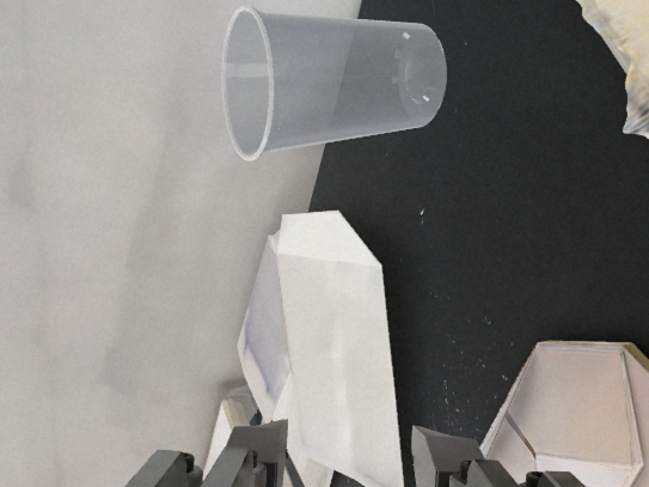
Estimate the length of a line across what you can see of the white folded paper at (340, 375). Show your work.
Actual size ≈ 19.7 cm
Endpoints: (323, 212), (351, 478)
Size in pixels = √((351 − 323)² + (478 − 212)²) = 267 px
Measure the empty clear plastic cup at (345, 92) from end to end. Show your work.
Actual size ≈ 12.9 cm
Endpoints: (221, 79), (440, 103)
Size in pixels = √((440 − 221)² + (103 − 79)²) = 220 px
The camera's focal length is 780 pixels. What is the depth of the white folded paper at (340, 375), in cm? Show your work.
Distance = focal length × actual size / size in pixels = 780 × 19.7 / 267 = 57.6 cm
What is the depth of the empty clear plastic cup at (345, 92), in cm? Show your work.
Distance = focal length × actual size / size in pixels = 780 × 12.9 / 220 = 45.7 cm
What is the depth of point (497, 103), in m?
0.402
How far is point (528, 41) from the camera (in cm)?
37.5
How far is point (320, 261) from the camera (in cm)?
57.1
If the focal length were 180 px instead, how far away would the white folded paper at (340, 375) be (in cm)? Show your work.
Distance = focal length × actual size / size in pixels = 180 × 19.7 / 267 = 13.3 cm
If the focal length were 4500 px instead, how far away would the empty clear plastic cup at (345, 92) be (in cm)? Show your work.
Distance = focal length × actual size / size in pixels = 4500 × 12.9 / 220 = 263.9 cm
